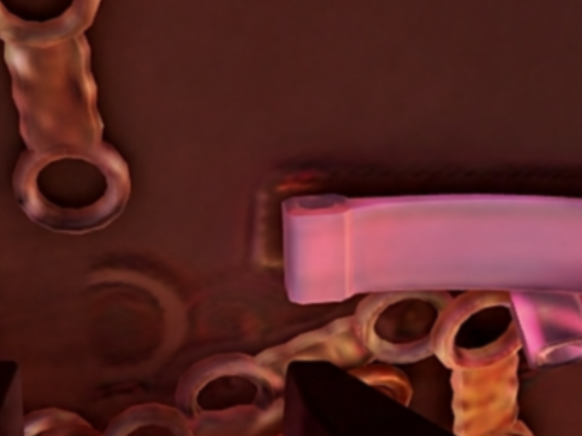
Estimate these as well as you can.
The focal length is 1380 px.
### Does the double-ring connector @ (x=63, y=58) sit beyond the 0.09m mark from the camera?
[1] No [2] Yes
2

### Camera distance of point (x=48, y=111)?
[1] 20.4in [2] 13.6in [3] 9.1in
3

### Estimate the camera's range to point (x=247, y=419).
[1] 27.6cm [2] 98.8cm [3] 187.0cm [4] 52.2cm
1

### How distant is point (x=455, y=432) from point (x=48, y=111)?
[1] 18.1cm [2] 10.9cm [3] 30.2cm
2

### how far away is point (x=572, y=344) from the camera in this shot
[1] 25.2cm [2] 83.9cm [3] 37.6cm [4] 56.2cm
1

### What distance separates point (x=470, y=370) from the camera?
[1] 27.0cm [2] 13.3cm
1

